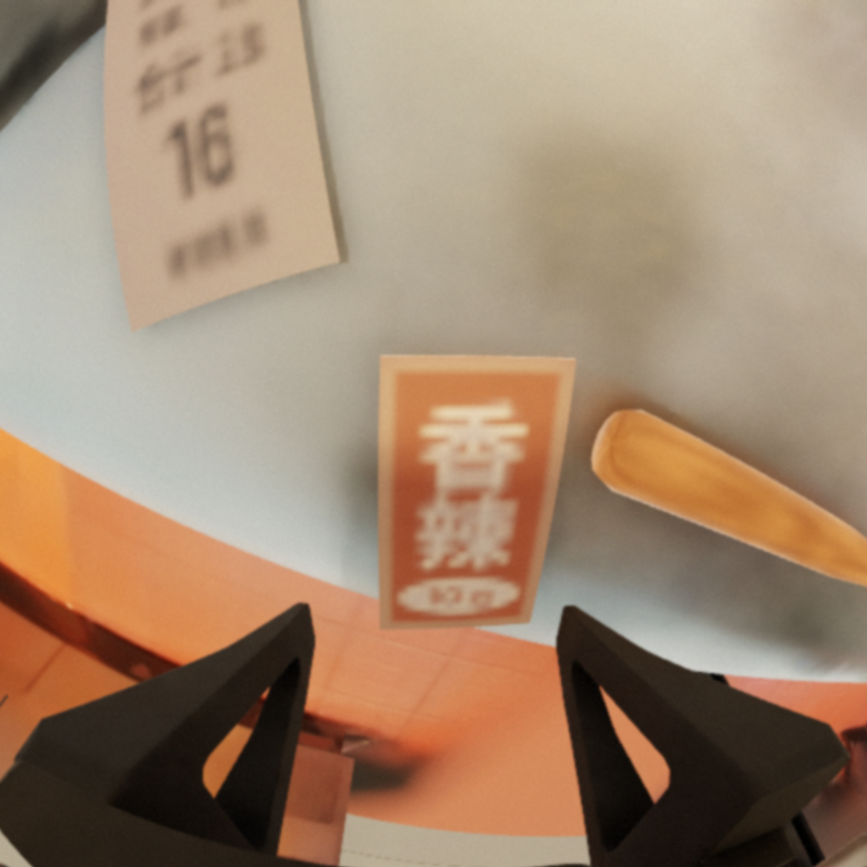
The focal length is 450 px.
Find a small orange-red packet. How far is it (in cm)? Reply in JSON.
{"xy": [437, 449], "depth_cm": 11.4}
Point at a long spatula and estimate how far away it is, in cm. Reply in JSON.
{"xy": [666, 475], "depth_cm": 9.3}
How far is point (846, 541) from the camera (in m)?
0.106
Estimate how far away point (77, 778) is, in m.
0.030
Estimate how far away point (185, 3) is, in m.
0.068
